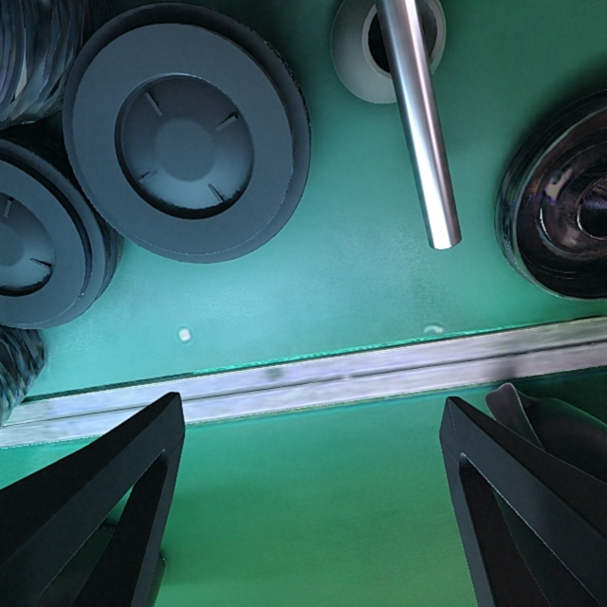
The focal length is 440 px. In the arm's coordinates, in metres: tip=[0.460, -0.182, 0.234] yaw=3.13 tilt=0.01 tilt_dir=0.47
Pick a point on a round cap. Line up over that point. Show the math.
Round cap: at (204, 94)
Spot straight below the gripper: (314, 204)
Error right in the image ≈ -0.056 m
Error up in the image ≈ 0.068 m
Image right, in the arm's axes = (cos(yaw), sin(yaw)) = (cos(3.13), sin(3.13)) = (-1.000, 0.012)
Image up, in the arm's axes = (-sin(yaw), cos(yaw)) = (-0.012, -1.000)
Move = error right * image right + error up * image up = -0.056 * (-1.000, 0.012) + 0.068 * (-0.012, -1.000) = (0.055, -0.069) m
Target = tip + move = (0.460, -0.182) + (0.055, -0.069) = (0.515, -0.251) m
Distance to move = sqrt(0.055^2 + (-0.069)^2) = 0.088 m
Already lined up (within 0.02 m)? 0.088 >= 0.02, so no
